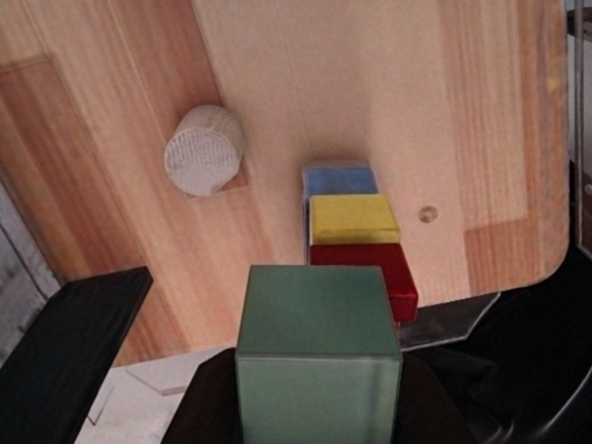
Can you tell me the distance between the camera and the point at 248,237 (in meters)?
0.254

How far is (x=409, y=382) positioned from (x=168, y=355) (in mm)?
206

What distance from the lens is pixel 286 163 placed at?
23.6 centimetres

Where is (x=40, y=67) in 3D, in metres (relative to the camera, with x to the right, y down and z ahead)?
(-0.103, -0.062, 0.216)

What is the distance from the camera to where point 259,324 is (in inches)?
3.85

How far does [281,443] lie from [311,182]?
12.2 centimetres

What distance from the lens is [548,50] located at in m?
0.214

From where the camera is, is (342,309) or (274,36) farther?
(274,36)

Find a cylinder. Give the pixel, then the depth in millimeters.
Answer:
[209,152], 202 millimeters

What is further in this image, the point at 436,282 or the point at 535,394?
the point at 535,394

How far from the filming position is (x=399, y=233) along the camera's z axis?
170 mm

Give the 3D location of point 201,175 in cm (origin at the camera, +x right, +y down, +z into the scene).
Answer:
(-3.6, -1.8, 20.6)

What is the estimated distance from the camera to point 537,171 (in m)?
0.238

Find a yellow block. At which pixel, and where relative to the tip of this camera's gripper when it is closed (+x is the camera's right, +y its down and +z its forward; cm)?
[324,214], offset (0.6, -4.1, 5.7)

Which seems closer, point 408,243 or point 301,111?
point 301,111

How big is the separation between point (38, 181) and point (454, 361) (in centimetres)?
28.5

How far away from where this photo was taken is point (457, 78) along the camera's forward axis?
0.219 m

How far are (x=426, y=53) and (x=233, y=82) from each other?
0.078m

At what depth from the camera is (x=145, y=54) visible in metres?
0.214
